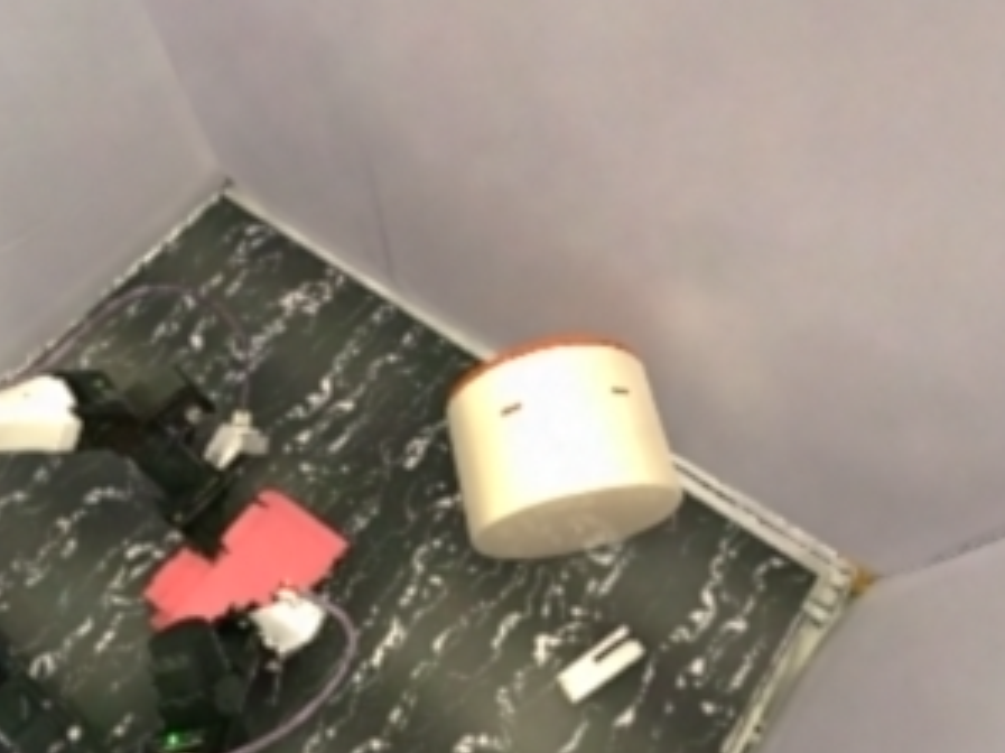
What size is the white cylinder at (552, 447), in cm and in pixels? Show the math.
Physical span ≈ 22.8 cm
Opposite edges: (457, 472), (658, 421)
Span in pixels = √((658 - 457)² + (472 - 421)²) = 207 px
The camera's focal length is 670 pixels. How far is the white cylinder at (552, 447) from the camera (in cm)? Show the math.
Distance = focal length · physical span / span in pixels = 670 · 22.8 / 207 = 73.8 cm
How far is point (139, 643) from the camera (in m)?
0.856
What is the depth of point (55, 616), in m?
0.870
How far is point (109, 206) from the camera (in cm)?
103.0
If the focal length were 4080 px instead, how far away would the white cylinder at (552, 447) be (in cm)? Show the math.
Distance = focal length · physical span / span in pixels = 4080 · 22.8 / 207 = 449.4 cm
